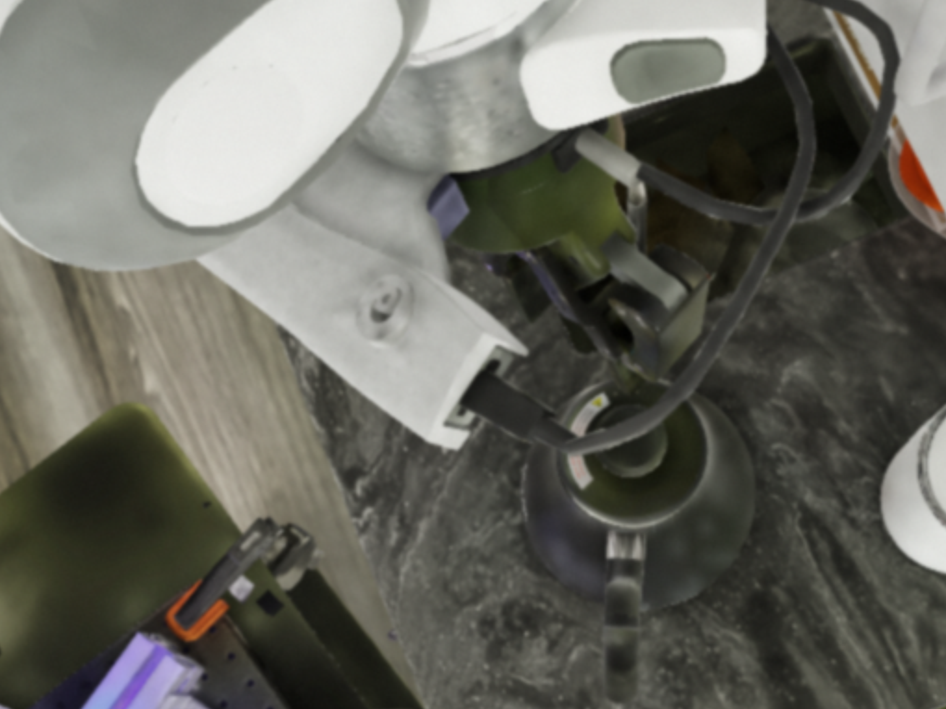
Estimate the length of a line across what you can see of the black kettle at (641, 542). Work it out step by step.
Physical span ≈ 13.6 cm
Opposite edges: (560, 582), (756, 487)
Span in the image = √((756 - 560)² + (582 - 487)²) = 218 px
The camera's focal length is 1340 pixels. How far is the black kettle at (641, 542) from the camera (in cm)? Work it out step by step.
Depth = focal length × physical span / span in the image = 1340 × 13.6 / 218 = 83.6 cm
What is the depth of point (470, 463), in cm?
89.3
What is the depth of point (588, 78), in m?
0.37
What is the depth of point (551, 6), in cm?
35.0
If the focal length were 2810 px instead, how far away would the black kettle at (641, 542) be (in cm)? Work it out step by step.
Depth = focal length × physical span / span in the image = 2810 × 13.6 / 218 = 175.3 cm
